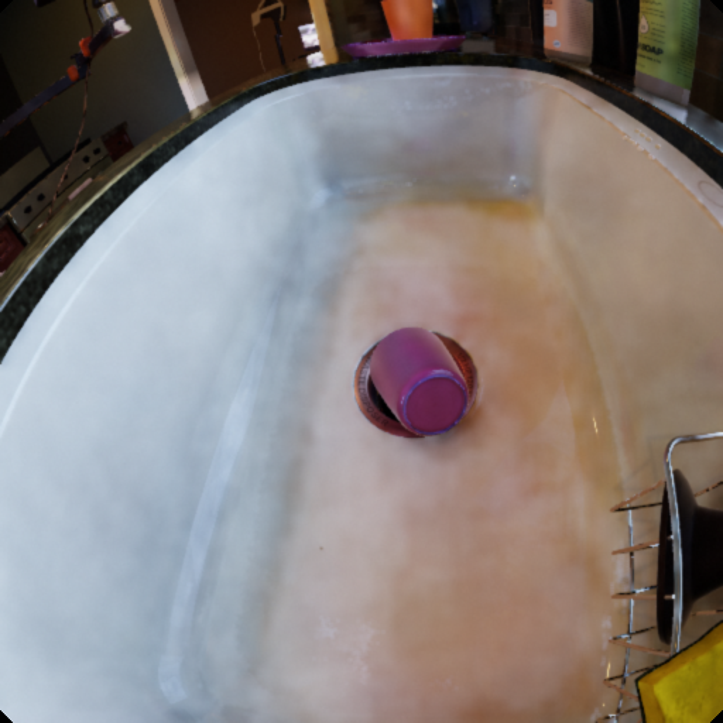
### How do the metal wire rack located at [698, 438] and the soap bottle located at [575, 44] compare, which is closer to the camera? Answer in a sentence.
In the depth comparison of the metal wire rack located at [698, 438] and the soap bottle located at [575, 44], the closer one is the metal wire rack.

### camera to the spot at [479, 52] distance pls
Answer in a sentence.
From the lens, the spot at [479, 52] is about 311 mm away.

### The purple plate located at [431, 44] or the purple cup located at [437, 397]: which one is farther away from the camera? Answer in a sentence.
When the purple plate located at [431, 44] and the purple cup located at [437, 397] are compared by camera distance, the farther is the purple plate.

### Estimate the distance between the camera and the spot at [686, 555]. Answer in a sentence.
Measured from the camera, the spot at [686, 555] is 76 mm away.

